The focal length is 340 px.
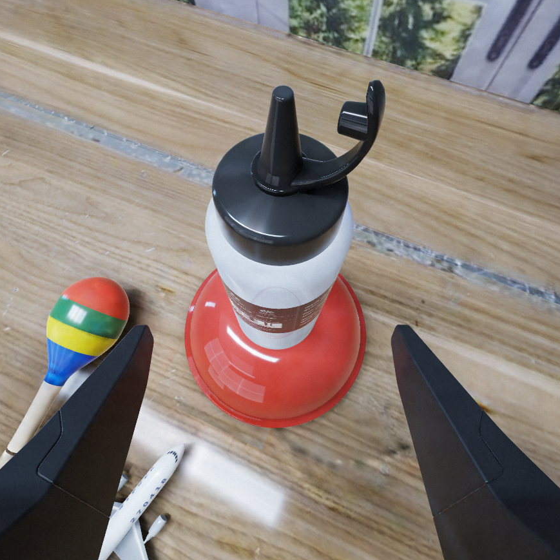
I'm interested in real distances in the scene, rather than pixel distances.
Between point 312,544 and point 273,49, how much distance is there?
55.0 centimetres

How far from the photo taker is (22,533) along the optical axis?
0.232ft

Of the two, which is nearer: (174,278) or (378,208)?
(174,278)

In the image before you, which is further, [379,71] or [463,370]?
[379,71]

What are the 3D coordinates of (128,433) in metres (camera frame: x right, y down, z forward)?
(-0.048, 0.048, 0.111)

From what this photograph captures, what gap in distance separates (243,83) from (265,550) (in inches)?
19.17

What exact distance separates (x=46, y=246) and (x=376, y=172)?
36.2cm

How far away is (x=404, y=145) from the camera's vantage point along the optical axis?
39.8cm

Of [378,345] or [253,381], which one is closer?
[253,381]

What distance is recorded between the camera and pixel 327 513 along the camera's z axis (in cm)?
27.1

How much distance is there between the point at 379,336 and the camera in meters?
0.319

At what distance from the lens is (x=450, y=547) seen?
3.87 inches

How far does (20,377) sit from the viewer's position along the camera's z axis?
301 mm

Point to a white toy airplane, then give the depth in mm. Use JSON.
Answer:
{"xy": [129, 528], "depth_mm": 251}

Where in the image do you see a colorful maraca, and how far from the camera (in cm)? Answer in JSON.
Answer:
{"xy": [104, 319], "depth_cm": 27.2}

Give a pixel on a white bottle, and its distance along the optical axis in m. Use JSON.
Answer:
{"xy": [268, 316], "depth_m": 0.163}

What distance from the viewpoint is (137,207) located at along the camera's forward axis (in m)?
0.363

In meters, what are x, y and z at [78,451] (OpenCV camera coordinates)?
(-0.049, 0.042, 0.086)

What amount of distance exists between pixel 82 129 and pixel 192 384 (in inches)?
13.06

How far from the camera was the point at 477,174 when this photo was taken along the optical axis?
1.261 ft
